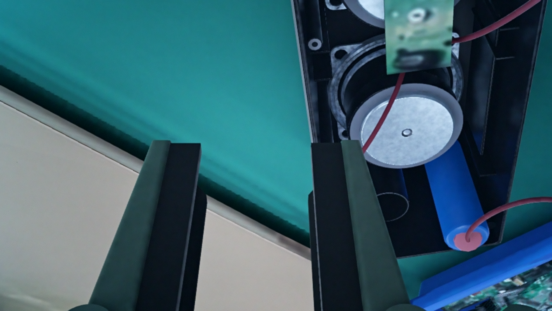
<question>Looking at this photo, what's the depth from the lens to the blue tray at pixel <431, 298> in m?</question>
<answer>0.407 metres</answer>
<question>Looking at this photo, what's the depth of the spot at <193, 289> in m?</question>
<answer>0.133 metres</answer>
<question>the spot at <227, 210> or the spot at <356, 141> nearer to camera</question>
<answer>the spot at <356, 141></answer>
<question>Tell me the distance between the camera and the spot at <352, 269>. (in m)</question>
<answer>0.115 metres</answer>
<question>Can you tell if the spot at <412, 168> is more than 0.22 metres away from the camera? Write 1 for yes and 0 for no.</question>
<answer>1</answer>
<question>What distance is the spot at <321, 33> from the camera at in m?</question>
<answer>0.222 metres</answer>
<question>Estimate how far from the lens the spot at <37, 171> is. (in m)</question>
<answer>0.335 metres</answer>
